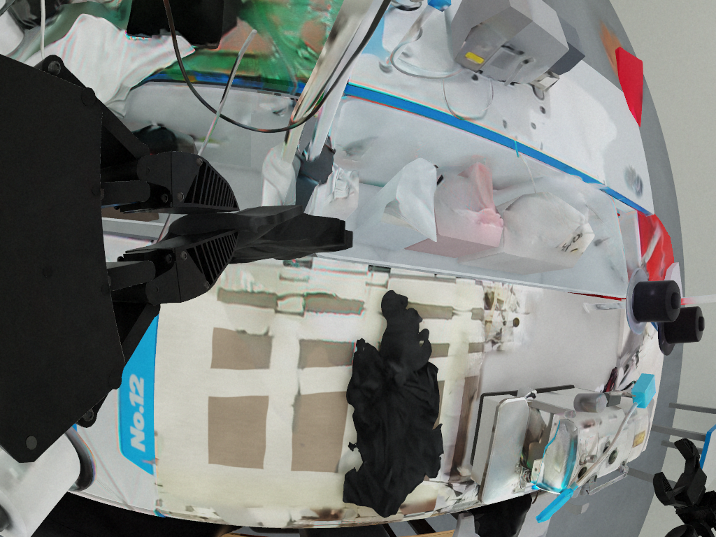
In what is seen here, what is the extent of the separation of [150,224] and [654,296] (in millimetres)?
953

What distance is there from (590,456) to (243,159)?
3.357 feet

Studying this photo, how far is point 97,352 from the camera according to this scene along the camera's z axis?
0.063m

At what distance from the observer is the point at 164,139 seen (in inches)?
26.63

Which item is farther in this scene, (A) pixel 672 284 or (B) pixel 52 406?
(A) pixel 672 284

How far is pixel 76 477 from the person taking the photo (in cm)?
24.8

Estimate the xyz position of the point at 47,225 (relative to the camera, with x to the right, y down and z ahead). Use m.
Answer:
(-0.065, -0.009, 0.049)

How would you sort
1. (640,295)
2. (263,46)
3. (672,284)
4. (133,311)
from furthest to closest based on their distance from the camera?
(263,46), (640,295), (672,284), (133,311)

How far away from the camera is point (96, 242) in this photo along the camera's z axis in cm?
6.5

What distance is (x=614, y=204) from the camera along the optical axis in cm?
89.3

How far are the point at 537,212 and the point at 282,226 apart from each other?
816 mm

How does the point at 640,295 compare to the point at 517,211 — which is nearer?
the point at 640,295

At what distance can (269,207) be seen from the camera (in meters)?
0.246

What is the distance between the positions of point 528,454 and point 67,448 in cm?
72.8

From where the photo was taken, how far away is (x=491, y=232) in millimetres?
851

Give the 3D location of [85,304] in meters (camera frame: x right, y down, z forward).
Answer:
(-0.063, 0.008, 0.061)

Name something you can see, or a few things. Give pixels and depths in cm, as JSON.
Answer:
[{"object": "sewing machine plate", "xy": [496, 481], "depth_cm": 51.3}, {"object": "black thread cone", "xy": [663, 303], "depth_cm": 43.4}, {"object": "black garment", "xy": [277, 234], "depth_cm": 27.3}, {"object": "white bag", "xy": [542, 232], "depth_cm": 83.5}, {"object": "plastic bag", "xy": [405, 207], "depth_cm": 70.6}]

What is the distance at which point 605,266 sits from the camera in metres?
0.911
